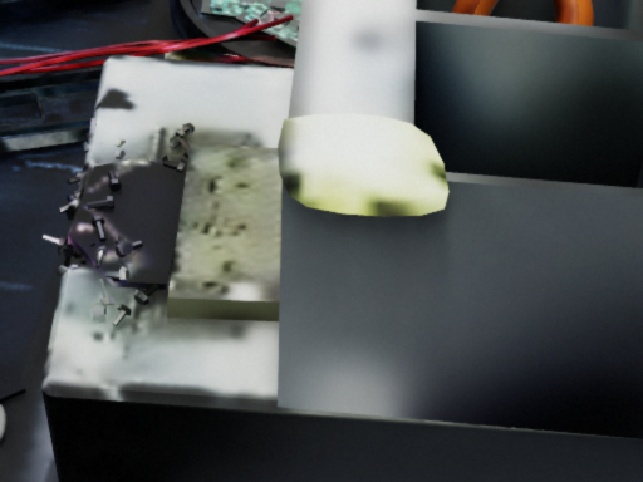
When you look at this photo, can you tell me which of the two, the point at (x=641, y=353) or the red wires located at (x=156, y=52), is positioned farther away from the camera that took it?
the red wires located at (x=156, y=52)
When you look at this photo, can you tell me which of the two, the point at (x=215, y=230) or the point at (x=600, y=306), is positioned farther away from the camera that took it?
the point at (x=215, y=230)
When you look at this photo, can you tell me which of the two, the point at (x=279, y=196) or the point at (x=442, y=244), is positioned farther away from the camera that took it?
the point at (x=279, y=196)
When you look at this photo, can you tell me which of the two, the point at (x=87, y=113) or the dark flat plate located at (x=129, y=220), is positioned farther away from the camera that took it?
the point at (x=87, y=113)
Compute the norm of the vector from the point at (x=600, y=306) to the red wires located at (x=156, y=52). In cm, please.
27.9 centimetres
